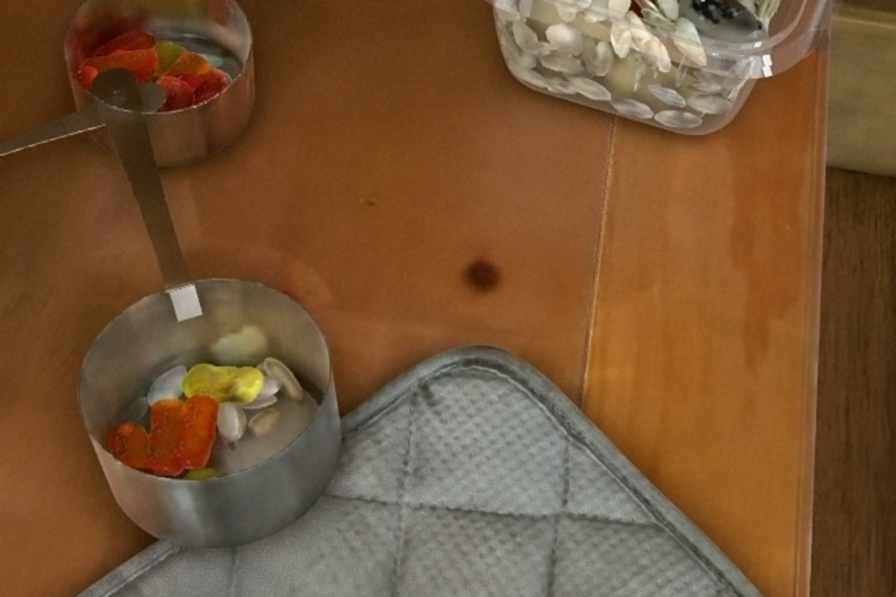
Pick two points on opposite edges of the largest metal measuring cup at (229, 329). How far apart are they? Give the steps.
Real span ~ 7.3 cm
Edges: (110, 322), (325, 336)
Apparent span = sqrt((325 - 110)**2 + (336 - 322)**2) = 215 px
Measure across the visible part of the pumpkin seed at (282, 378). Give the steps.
Real span ~ 1.9 cm
Edges: (266, 358), (300, 400)
Apparent span = sqrt((300 - 266)**2 + (400 - 358)**2) = 54 px
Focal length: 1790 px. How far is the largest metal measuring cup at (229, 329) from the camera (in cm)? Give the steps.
Depth = focal length * real span / apparent span = 1790 * 7.3 / 215 = 60.8 cm
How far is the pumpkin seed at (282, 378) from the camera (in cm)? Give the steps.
Depth = focal length * real span / apparent span = 1790 * 1.9 / 54 = 63.0 cm
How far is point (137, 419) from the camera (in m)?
0.627
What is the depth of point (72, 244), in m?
0.669
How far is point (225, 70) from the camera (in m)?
0.718
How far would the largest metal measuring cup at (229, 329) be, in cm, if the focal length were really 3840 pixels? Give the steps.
Depth = focal length * real span / apparent span = 3840 * 7.3 / 215 = 130.4 cm
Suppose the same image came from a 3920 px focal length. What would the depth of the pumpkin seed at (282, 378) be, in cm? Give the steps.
Depth = focal length * real span / apparent span = 3920 * 1.9 / 54 = 137.9 cm
